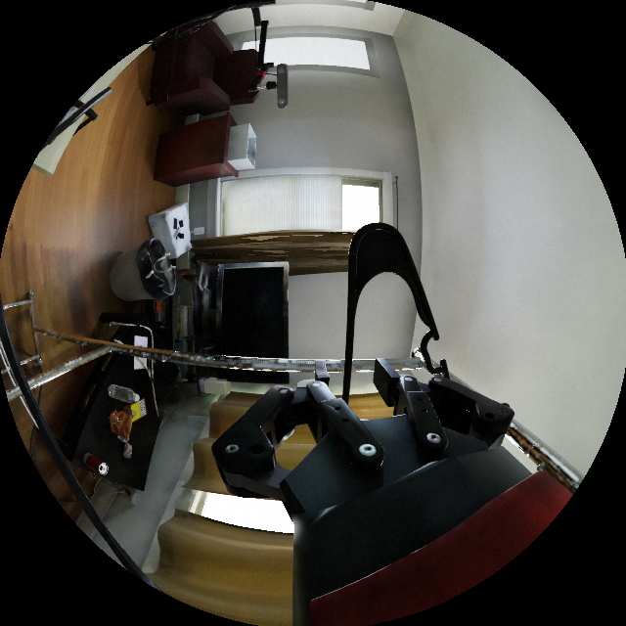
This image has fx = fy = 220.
Q: Which of the metal clothes rack at 211,360 and the dark clothes hanger at 392,254 is at the greater distance from the camera?
A: the metal clothes rack
Q: What is the depth value of pixel 297,411?
A: 4 in
Q: How much distance separates the camera from pixel 355,278?
A: 6 in
Q: what depth is pixel 252,450 at
A: 3 in
